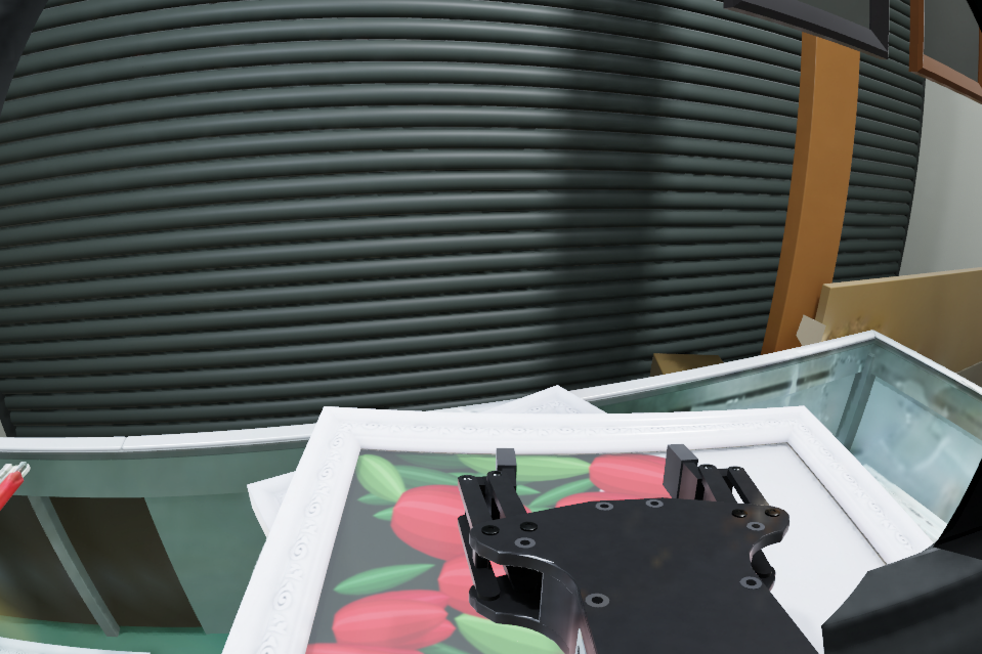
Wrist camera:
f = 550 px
**Question:** L/R offset to the point at [649, 422] from the tips in cm? Reply in plain English.
**Answer:** 7.0 centimetres right to line up with the point at [649, 422].

**Question:** L/R offset to the point at [302, 528] from the tips in cm? Reply in plain English.
**Answer:** 13.0 centimetres left to line up with the point at [302, 528].

**Question:** L/R offset to the point at [288, 534] from the tips in cm? Reply in plain English.
**Answer:** 13.5 centimetres left to line up with the point at [288, 534].

**Question:** What is the distance between the camera and the point at [649, 422] in cm? Reply in plain English.
**Answer:** It's about 34.8 centimetres away.

**Question:** Tool tip moves 4 centimetres along its heading. Still short of the point at [288, 534] afterwards? Yes or no?
**Answer:** no

**Question:** How far should the end effector advance along its axis to be level with the point at [302, 528] in cm? Reply in plain English.
**Answer:** Still 3.6 centimetres.

